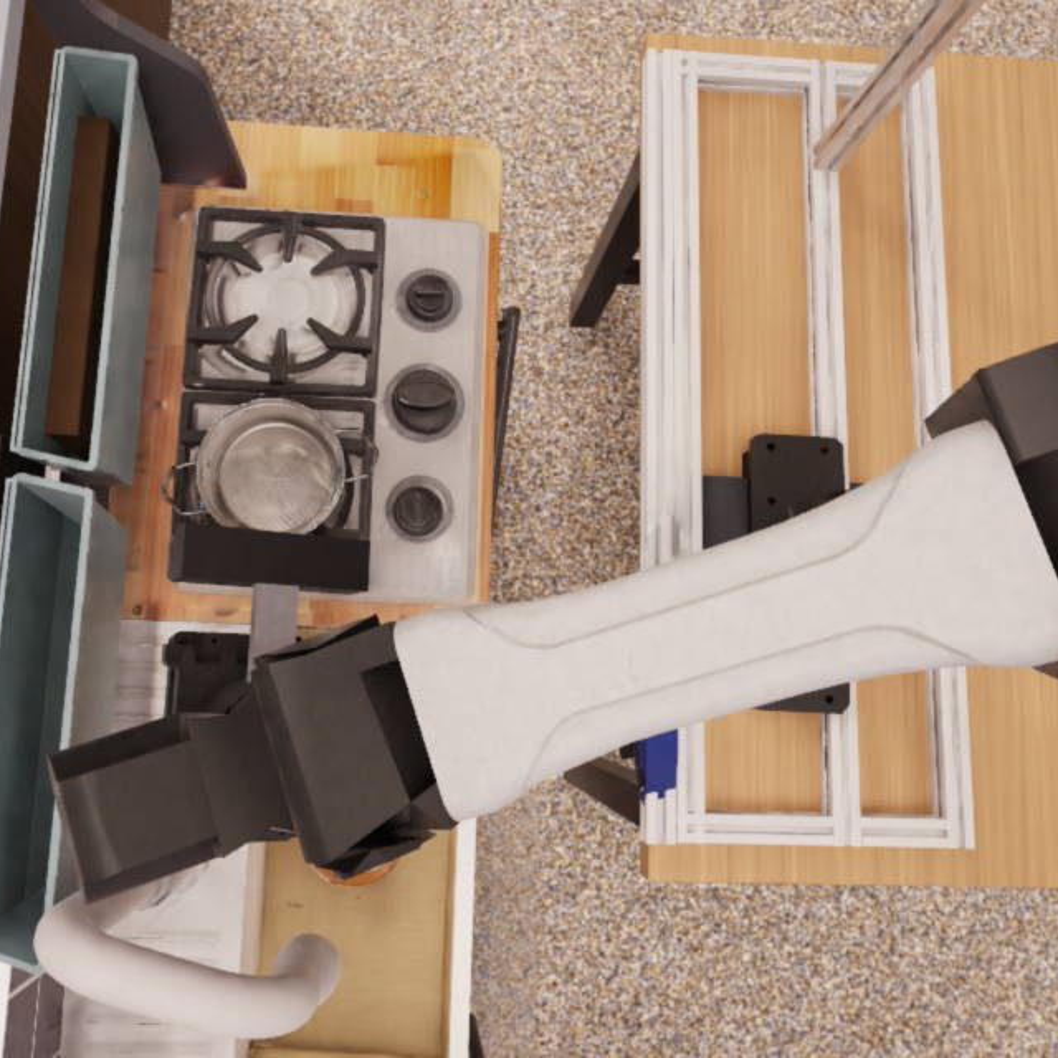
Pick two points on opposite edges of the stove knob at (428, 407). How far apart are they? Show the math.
Physical span ≈ 4.9 cm
Opposite edges: (400, 378), (447, 426)
Apparent span = sqrt((447 - 400)^2 + (426 - 378)^2) = 67 px
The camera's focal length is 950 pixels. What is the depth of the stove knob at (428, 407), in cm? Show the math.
Depth = focal length * physical span / apparent span = 950 * 4.9 / 67 = 69.5 cm
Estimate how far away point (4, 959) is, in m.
0.482
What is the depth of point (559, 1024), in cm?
115.1
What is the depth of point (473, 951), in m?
1.157
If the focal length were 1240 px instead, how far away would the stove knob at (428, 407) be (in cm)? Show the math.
Depth = focal length * physical span / apparent span = 1240 * 4.9 / 67 = 90.7 cm
